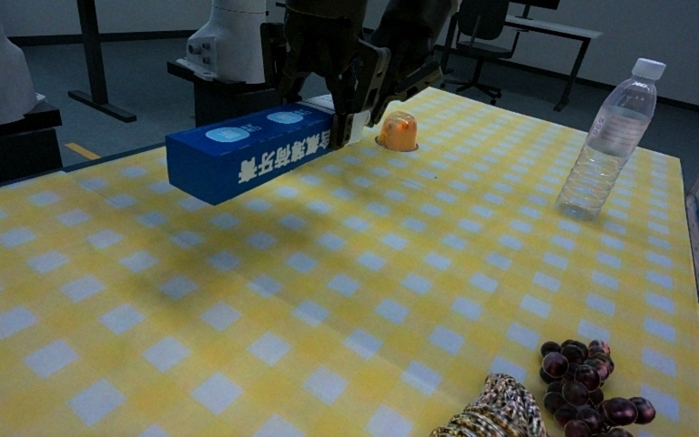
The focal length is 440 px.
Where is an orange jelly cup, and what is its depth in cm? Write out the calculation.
Pixel: (403, 123)
Endpoints: (396, 111), (396, 150)
Size in the image = 150 - 111 = 39 px
Physical size ≈ 7.2 cm
Distance = focal length * physical size / size in the image = 440 * 7.2 / 39 = 81.2 cm
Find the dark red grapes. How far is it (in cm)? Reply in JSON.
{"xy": [570, 355], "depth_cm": 35.7}
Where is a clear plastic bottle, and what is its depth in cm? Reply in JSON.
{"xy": [600, 145], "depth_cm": 58.6}
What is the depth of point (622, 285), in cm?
50.5
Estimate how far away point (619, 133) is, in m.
0.568
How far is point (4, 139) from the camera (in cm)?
60.8
